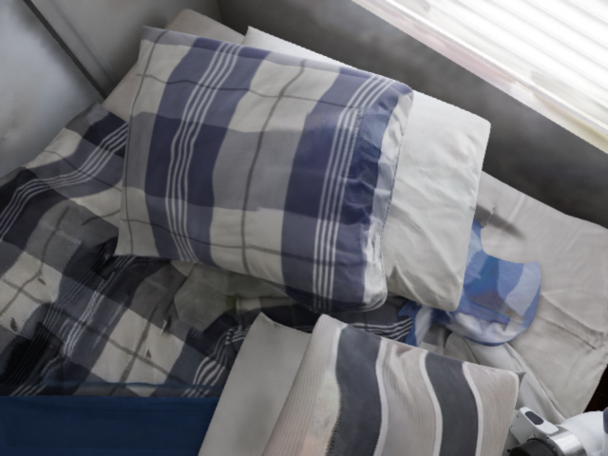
Depth reading at point column 171, row 281, in m? Roughly is fine. Just the number. 1.04
Depth reading at the blue plaid pillow at pixel column 207, row 147, in m? Roughly is fine. Just the number. 0.82
Depth reading at point column 523, row 246, in m? Roughly is fine. Just the number. 1.12
Depth reading at point column 542, row 407, in m? Roughly is fine. Just the number. 0.99
Depth reading at point column 444, row 139, in m? Roughly is fine. Just the number. 0.96
Depth reading at point column 357, row 227, in m? Roughly is fine. Just the number. 0.78
For this image, is the camera closer to point column 142, row 227 or not, when compared with point column 502, row 436? (Y/N) N
